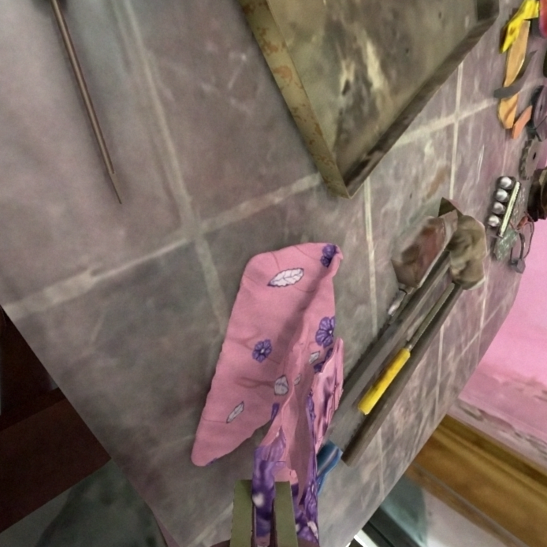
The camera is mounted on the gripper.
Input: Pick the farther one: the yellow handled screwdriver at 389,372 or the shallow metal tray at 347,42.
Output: yellow handled screwdriver
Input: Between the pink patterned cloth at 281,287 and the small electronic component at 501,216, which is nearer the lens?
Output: pink patterned cloth
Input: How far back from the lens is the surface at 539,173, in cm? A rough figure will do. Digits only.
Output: 50
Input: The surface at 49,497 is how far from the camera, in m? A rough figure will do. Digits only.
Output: 0.29
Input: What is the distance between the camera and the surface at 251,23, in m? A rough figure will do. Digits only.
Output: 0.14
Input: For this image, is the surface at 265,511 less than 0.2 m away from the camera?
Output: yes
